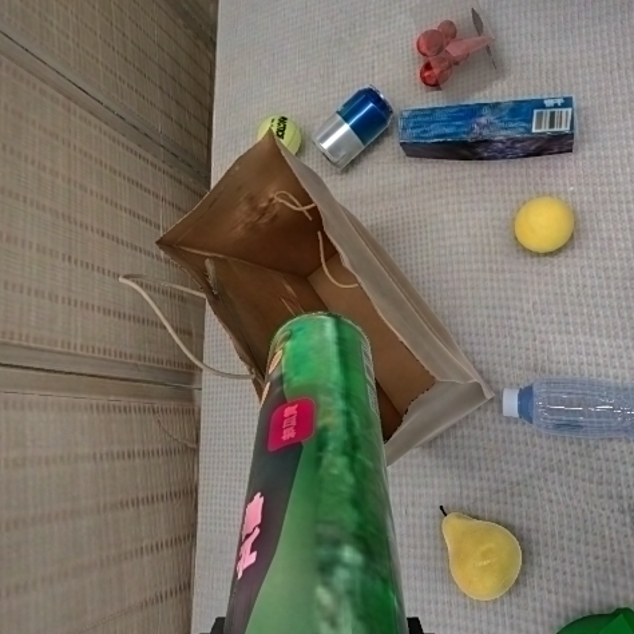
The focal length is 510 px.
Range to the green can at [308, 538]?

around 17cm

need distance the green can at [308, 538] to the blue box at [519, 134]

around 57cm

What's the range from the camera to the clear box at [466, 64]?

around 62cm

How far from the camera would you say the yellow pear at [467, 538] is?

around 53cm

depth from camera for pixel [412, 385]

around 64cm

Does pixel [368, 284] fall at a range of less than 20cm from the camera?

no

